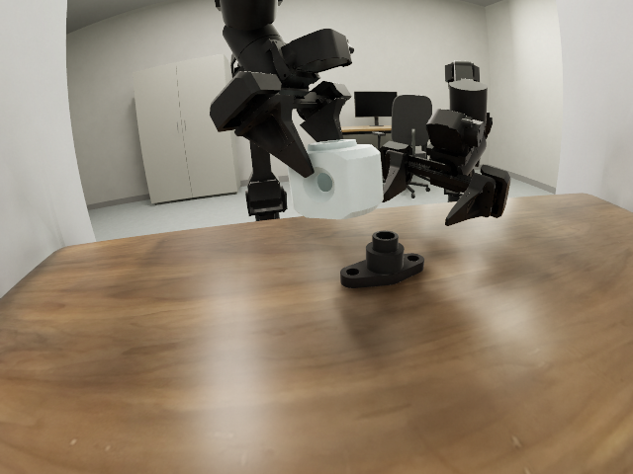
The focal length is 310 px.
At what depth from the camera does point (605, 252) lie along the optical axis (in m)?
0.34

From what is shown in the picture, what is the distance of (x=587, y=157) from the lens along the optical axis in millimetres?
670

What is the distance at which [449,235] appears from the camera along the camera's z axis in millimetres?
446

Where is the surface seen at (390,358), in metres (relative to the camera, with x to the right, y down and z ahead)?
(0.060, 0.099, 0.231)

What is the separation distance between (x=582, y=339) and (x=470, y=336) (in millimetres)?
122

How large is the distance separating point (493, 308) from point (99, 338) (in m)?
0.41

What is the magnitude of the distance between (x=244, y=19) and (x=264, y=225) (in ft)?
1.17

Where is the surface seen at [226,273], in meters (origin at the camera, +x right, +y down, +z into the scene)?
(-0.115, 0.046, 0.382)

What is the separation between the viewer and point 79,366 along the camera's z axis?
215mm

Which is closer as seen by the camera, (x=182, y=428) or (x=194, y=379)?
(x=182, y=428)

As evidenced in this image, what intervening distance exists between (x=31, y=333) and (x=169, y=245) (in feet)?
0.89

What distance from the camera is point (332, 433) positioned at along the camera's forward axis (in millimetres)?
172

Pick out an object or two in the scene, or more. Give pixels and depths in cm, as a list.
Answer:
- black holder (398, 266): 33.1 cm

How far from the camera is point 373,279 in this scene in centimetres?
33.0

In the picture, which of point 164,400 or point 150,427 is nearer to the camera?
point 150,427

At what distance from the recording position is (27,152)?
409mm

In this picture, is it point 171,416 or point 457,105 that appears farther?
point 457,105

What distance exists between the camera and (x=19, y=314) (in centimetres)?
28.0
